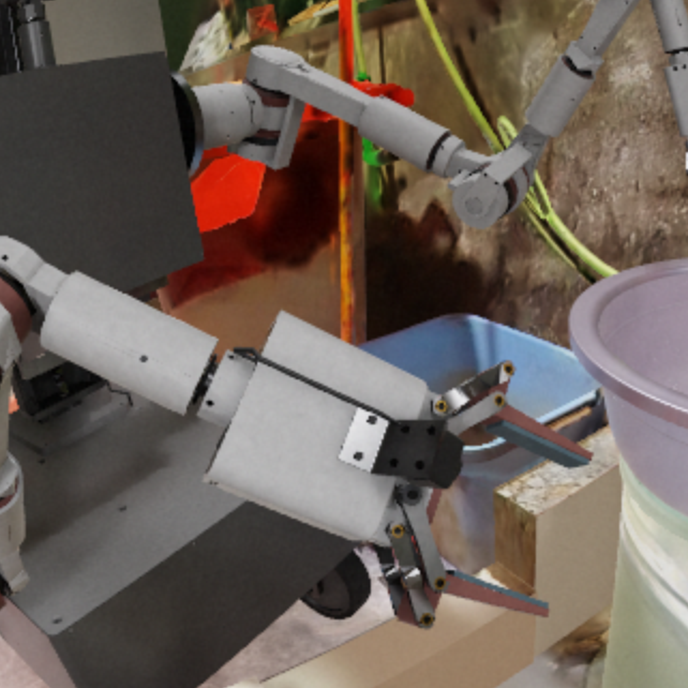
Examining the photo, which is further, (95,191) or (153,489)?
(153,489)

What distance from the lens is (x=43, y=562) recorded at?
67.2cm

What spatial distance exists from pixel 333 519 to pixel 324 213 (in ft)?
3.39

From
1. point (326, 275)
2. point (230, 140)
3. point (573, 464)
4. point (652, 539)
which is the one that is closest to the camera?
point (573, 464)

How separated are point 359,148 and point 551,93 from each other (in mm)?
627

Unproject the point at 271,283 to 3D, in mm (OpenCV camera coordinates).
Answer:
(-140, -115, 1274)

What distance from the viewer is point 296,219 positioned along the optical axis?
1.24 m

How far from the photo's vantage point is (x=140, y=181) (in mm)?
750

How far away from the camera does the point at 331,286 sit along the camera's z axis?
1.34 m

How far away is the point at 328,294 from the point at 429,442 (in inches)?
42.41

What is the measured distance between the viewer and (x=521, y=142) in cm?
83.9

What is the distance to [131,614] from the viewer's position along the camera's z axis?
2.072 feet

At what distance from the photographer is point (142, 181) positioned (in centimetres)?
75.2

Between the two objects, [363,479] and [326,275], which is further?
[326,275]

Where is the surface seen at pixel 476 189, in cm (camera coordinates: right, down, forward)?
(16.3, -18.8, 79.0)

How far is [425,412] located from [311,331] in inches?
2.75

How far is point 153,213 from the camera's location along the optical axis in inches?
30.36
